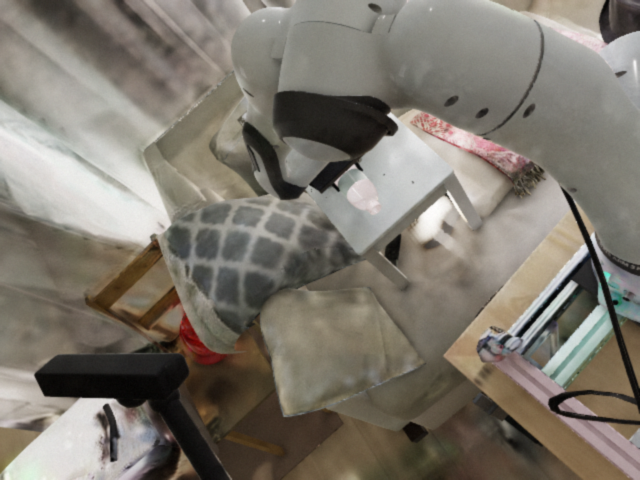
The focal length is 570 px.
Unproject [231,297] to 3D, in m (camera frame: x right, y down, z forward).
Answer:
(-0.208, 0.135, 1.337)

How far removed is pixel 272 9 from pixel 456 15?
22.2 centimetres

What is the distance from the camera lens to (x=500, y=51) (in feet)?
1.49

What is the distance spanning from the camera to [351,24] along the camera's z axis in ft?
1.64

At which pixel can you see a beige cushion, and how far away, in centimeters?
(310, 360), 123.9 centimeters

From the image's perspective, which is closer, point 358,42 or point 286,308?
point 358,42

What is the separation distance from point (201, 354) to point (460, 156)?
0.97 meters

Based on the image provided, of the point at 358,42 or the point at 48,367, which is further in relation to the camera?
the point at 48,367

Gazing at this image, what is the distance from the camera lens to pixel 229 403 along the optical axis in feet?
5.49

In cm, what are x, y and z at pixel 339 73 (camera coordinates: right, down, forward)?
(1.7, -14.5, 49.7)

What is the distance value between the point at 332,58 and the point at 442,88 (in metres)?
0.10

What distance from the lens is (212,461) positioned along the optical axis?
24.18 inches

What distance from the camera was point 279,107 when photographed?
1.710 feet

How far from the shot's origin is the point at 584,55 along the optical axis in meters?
0.49

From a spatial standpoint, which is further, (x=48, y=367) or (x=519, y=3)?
(x=519, y=3)

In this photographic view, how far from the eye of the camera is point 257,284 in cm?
132.4

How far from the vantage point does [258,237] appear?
1.39 meters

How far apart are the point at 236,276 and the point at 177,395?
0.70 meters
